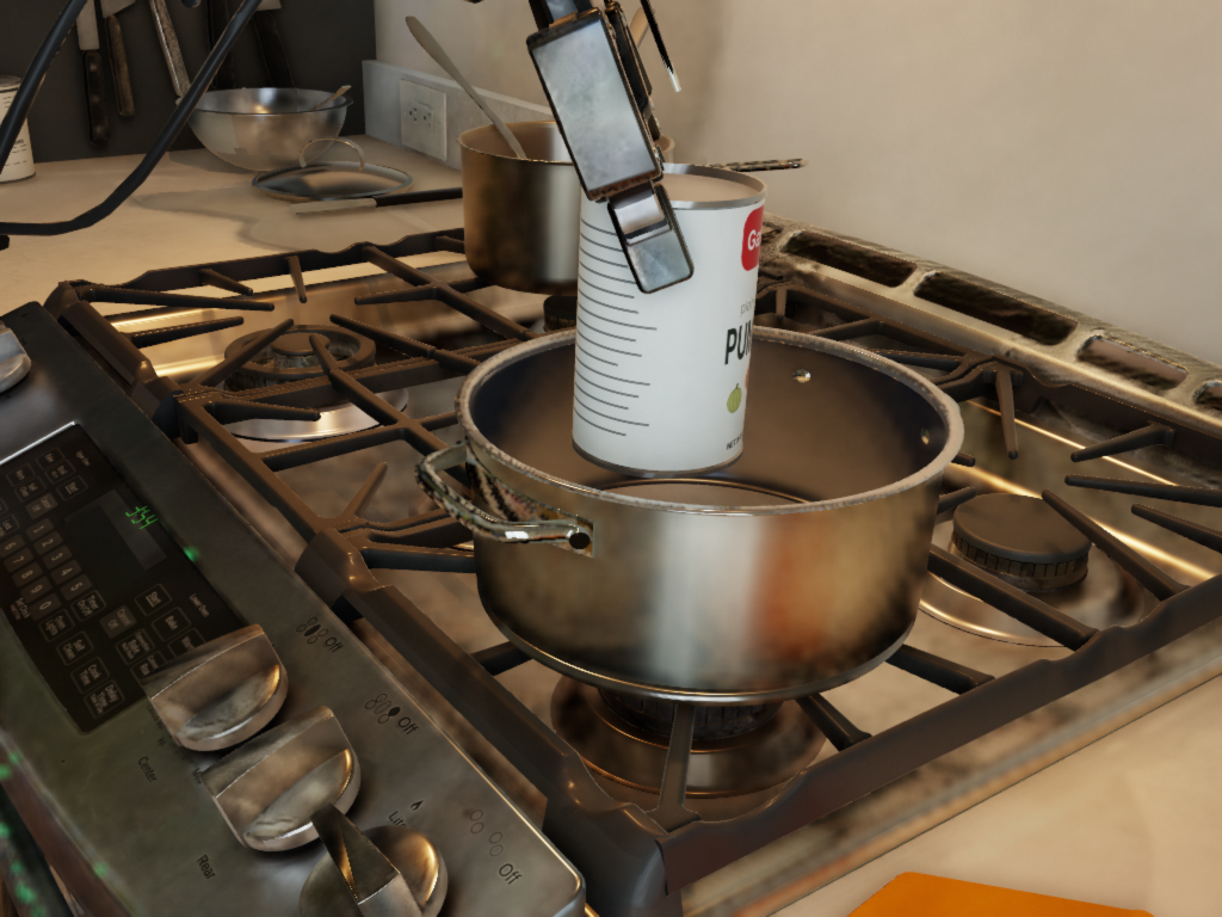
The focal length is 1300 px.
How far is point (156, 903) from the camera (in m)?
0.477
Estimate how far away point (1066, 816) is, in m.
0.528
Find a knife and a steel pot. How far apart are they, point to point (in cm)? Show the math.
Knife: at (92, 80), depth ≈ 158.1 cm
Steel pot: at (814, 608), depth ≈ 50.5 cm
Difference in the image plane ≈ 87.8 cm
Depth difference = 158.1 - 50.5 = 107.6 cm
Straight-line distance = √(difference in the image plane² + depth difference²) = √(87.8² + 107.6²) = 138.9 cm
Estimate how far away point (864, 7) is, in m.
1.054
